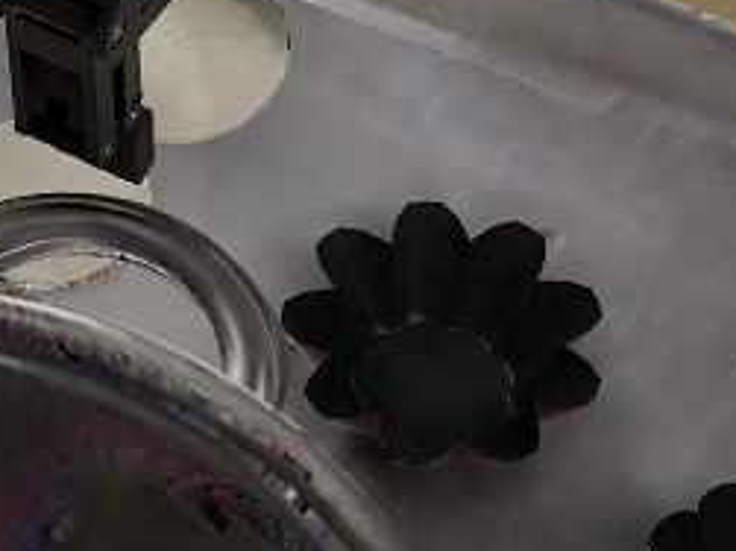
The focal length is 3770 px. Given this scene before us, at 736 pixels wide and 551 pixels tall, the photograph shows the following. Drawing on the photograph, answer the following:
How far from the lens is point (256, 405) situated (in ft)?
2.106

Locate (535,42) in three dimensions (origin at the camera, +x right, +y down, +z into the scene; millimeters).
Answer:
(37, -52, 839)

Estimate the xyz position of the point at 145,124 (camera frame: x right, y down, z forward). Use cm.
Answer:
(-4.2, -2.8, 71.1)

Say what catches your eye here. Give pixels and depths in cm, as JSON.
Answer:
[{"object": "flower mold", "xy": [455, 353], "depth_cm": 79.8}]

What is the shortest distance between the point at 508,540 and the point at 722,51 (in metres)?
0.126

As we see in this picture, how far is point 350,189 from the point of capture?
2.695ft

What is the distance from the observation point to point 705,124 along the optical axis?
83.5cm

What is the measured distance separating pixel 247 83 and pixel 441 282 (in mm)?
88

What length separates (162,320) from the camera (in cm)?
79.6

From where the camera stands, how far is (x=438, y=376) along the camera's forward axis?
2.604ft

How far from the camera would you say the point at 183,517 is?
663mm

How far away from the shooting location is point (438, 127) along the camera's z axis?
2.736 ft

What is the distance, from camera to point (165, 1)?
0.676m
